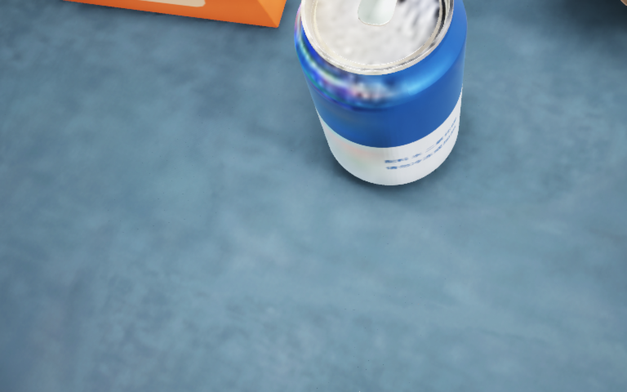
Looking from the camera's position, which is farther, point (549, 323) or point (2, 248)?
point (2, 248)

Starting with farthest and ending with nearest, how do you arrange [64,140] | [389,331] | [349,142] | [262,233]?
1. [64,140]
2. [262,233]
3. [389,331]
4. [349,142]

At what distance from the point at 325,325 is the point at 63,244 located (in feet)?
0.470

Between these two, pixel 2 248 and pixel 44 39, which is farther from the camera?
pixel 44 39

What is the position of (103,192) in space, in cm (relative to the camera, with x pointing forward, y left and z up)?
(37.2, 11.0, 0.2)

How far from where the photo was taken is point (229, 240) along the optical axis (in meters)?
0.352

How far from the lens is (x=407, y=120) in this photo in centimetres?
27.2

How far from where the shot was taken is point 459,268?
13.02 inches

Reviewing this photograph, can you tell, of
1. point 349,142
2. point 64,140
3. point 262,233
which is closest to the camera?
point 349,142

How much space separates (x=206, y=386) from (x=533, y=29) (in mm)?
240

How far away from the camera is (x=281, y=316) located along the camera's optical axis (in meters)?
0.336

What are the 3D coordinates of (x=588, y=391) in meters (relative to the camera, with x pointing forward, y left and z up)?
(0.304, -0.118, -0.084)

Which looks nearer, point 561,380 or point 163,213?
point 561,380

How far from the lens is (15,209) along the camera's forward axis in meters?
0.376

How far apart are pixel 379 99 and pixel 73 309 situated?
19.7cm

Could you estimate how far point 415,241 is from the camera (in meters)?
0.338

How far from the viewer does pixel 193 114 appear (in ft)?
1.239

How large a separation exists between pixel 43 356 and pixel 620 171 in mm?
291

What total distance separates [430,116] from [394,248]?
8.3 centimetres

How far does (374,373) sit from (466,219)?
0.084 metres

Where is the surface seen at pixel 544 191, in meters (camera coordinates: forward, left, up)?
(0.335, -0.109, 0.002)

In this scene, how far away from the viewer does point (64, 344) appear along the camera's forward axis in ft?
1.144

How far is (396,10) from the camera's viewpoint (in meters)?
0.255
